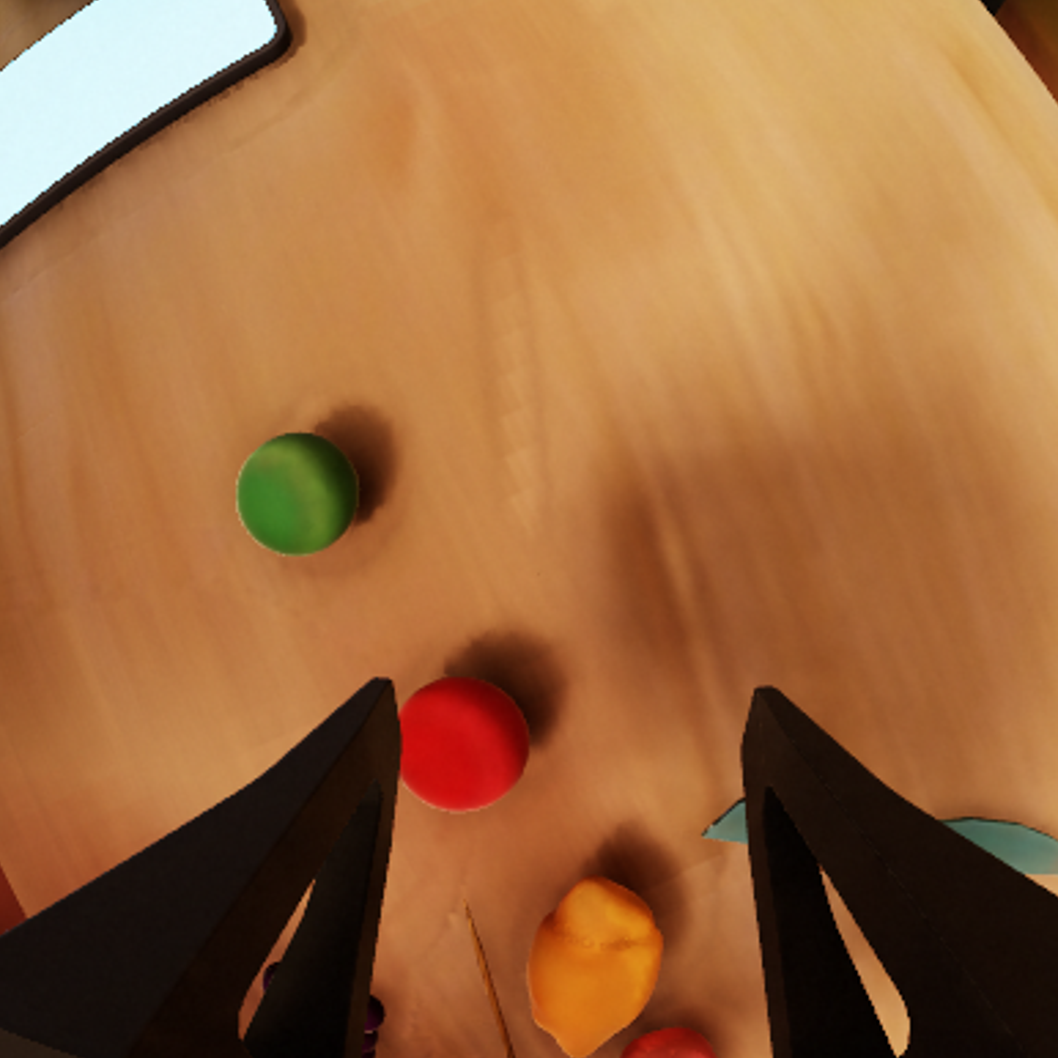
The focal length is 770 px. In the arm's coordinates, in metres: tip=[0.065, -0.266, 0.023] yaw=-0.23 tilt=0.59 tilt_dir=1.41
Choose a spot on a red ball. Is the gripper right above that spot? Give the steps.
Red ball: pixel (448, 716)
Where the gripper would land: (582, 661)
Offset right in the image ≈ -0.026 m
Offset up in the image ≈ -0.009 m
Image right, in the arm's axes = (cos(yaw), sin(yaw)) = (cos(-0.23), sin(-0.23)) = (0.974, -0.228)
Image up, in the arm's axes = (-sin(yaw), cos(yaw)) = (0.228, 0.974)
Move = offset right × image right + offset up × image up = -0.026 × (0.974, -0.228) + (-0.009) × (0.228, 0.974) = (-0.027, -0.003) m
Goal = tip + move = (0.065, -0.266) + (-0.027, -0.003) = (0.038, -0.269) m
Length of the move = √((-0.027)² + (-0.003)²) = 0.027 m
Lined up (within 0.02 m)? 0.027 ≥ 0.02, so no
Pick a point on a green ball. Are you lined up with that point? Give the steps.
Green ball: pixel (319, 489)
Where the gripper would land: (582, 661)
Offset right in the image ≈ -0.055 m
Offset up in the image ≈ 0.036 m
Image right, in the arm's axes = (cos(yaw), sin(yaw)) = (cos(-0.23), sin(-0.23)) = (0.974, -0.228)
Image up, in the arm's axes = (-sin(yaw), cos(yaw)) = (0.228, 0.974)
Move = offset right × image right + offset up × image up = -0.055 × (0.974, -0.228) + 0.036 × (0.228, 0.974) = (-0.045, 0.048) m
Goal = tip + move = (0.065, -0.266) + (-0.045, 0.048) = (0.020, -0.218) m
Length of the move = √((-0.045)² + 0.048²) = 0.066 m
Lined up (within 0.02 m)? 0.066 ≥ 0.02, so no
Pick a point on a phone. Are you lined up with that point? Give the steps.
Phone: pixel (39, 141)
Where the gripper would land: (582, 661)
Offset right in the image ≈ -0.174 m
Offset up in the image ≈ 0.145 m
Image right, in the arm's axes = (cos(yaw), sin(yaw)) = (cos(-0.23), sin(-0.23)) = (0.974, -0.228)
Image up, in the arm's axes = (-sin(yaw), cos(yaw)) = (0.228, 0.974)
Move = offset right × image right + offset up × image up = -0.174 × (0.974, -0.228) + 0.145 × (0.228, 0.974) = (-0.136, 0.181) m
Goal = tip + move = (0.065, -0.266) + (-0.136, 0.181) = (-0.071, -0.085) m
Length of the move = √((-0.136)² + 0.181²) = 0.226 m
Lined up (within 0.02 m)? 0.226 ≥ 0.02, so no
